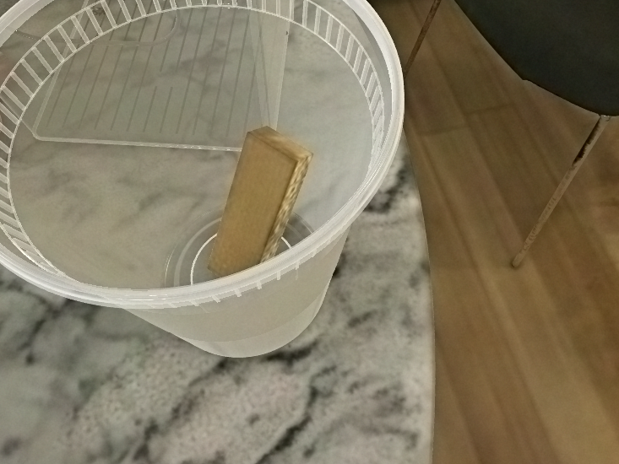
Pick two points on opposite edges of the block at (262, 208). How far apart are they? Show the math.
Physical size ≈ 2.9 cm
Endpoints: (228, 195), (288, 219)
Apparent size = √((288 − 228)² + (219 − 195)²) = 65 px
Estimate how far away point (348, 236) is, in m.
0.26
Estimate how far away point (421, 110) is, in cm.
123.1
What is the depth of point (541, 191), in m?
1.12
